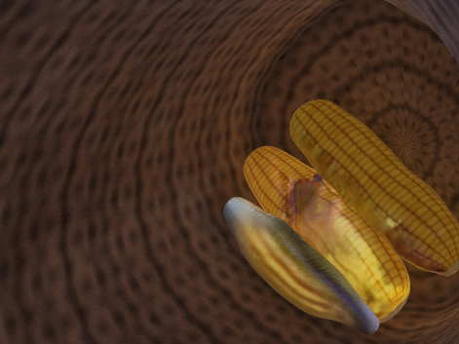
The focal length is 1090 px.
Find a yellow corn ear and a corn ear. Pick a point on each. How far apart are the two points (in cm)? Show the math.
Yellow corn ear: pixel (443, 247), depth ~ 74.8 cm
Corn ear: pixel (296, 255), depth ~ 77.1 cm
Difference in the image plane ~ 10.1 cm
Depth difference = 77.1 - 74.8 = 2.3 cm
Total distance = sqrt(difference in the image plane**2 + depth difference**2) = sqrt(10.1**2 + 2.3**2) = 10.4 cm
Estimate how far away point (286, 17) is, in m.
0.794
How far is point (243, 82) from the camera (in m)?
0.841
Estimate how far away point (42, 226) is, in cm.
68.4
